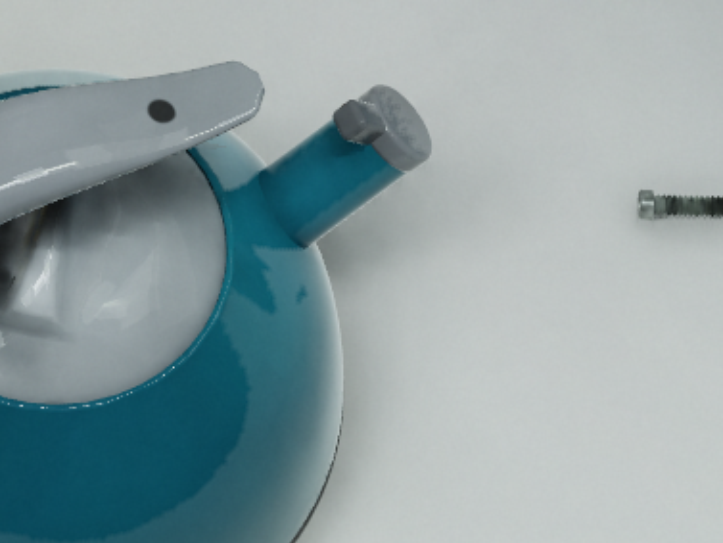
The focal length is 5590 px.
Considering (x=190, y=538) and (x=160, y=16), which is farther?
(x=160, y=16)

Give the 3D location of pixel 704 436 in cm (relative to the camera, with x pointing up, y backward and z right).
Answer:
(-3.5, -119.1, 7.3)

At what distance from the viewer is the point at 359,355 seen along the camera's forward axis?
119.5 cm

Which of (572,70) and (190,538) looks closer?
(190,538)

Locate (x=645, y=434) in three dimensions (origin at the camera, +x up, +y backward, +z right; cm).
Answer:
(-3.5, -119.1, 6.0)

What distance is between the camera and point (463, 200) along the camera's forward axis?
1.212 m

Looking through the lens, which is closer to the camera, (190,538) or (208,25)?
(190,538)

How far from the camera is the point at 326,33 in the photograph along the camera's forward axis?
122.7 centimetres

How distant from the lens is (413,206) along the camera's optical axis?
3.971 feet

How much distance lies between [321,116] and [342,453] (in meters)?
0.080

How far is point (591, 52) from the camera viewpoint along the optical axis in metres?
1.229

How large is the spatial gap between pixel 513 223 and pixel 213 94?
0.475 feet

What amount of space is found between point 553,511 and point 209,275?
108 mm

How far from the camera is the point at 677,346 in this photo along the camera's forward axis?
1200 millimetres

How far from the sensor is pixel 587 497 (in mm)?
1184

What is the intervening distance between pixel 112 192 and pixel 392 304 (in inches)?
4.07

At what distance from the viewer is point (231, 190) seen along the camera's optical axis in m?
1.131

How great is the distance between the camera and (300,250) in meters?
1.148

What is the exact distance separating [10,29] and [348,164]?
11.8 centimetres

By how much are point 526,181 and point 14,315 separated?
15.6 centimetres

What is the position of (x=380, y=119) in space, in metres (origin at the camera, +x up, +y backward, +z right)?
(0.031, -1.131, 0.004)
